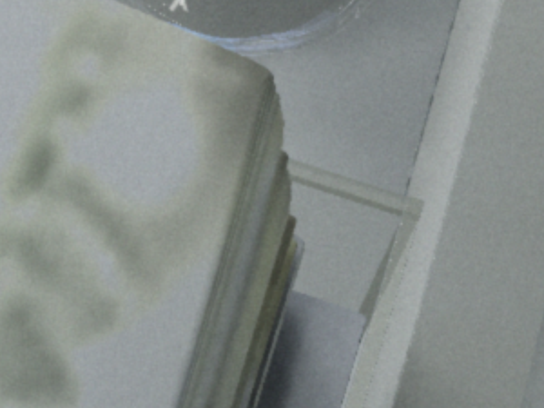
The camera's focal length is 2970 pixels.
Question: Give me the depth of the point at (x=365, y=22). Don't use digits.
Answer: five hundred ninety-eight millimetres

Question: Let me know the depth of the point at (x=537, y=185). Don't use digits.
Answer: four hundred seventy-five millimetres

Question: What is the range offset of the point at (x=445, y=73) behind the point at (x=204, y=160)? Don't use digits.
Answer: two hundred fifteen millimetres

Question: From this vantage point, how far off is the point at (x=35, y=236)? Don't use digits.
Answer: three hundred fifty-three millimetres

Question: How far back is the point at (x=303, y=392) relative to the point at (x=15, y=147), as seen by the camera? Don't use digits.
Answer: seventy-eight millimetres

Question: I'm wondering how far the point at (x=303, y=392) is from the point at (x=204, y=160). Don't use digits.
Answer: eighty millimetres

